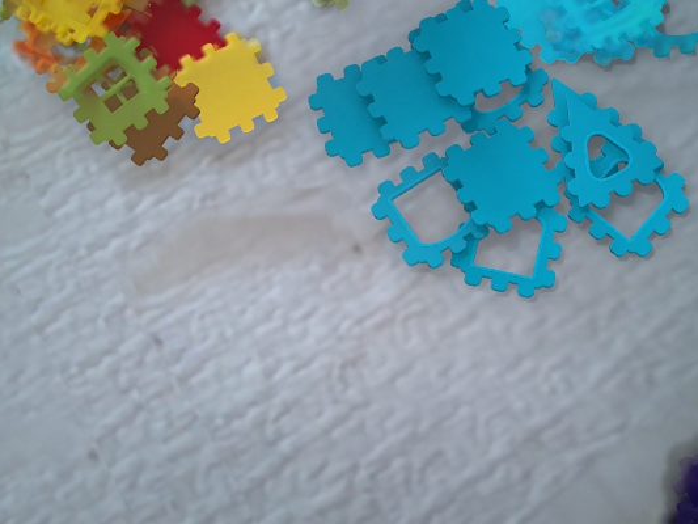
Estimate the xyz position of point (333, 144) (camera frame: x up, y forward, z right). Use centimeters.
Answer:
(6.3, 103.1, -0.8)

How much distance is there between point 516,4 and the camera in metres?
1.05

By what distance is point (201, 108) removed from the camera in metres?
1.04

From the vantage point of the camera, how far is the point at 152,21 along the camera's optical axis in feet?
3.47

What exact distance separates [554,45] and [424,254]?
0.14m

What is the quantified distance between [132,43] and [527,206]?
0.754 feet

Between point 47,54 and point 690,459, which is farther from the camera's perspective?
point 47,54

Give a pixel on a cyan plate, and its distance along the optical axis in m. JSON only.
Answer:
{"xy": [421, 106], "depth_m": 1.030}

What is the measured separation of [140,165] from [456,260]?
0.581 feet

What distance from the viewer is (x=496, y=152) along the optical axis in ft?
3.35

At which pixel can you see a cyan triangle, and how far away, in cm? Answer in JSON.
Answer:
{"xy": [638, 164], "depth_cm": 101.6}

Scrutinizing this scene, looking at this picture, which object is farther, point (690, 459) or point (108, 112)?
point (108, 112)

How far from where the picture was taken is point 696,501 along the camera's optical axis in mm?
966

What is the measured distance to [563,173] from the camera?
102.4cm

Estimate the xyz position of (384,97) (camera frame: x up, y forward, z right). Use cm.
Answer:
(8.8, 103.2, 1.9)

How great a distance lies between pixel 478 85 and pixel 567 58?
54mm

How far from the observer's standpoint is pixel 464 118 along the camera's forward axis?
3.369 ft

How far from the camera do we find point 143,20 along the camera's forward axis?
1058 mm
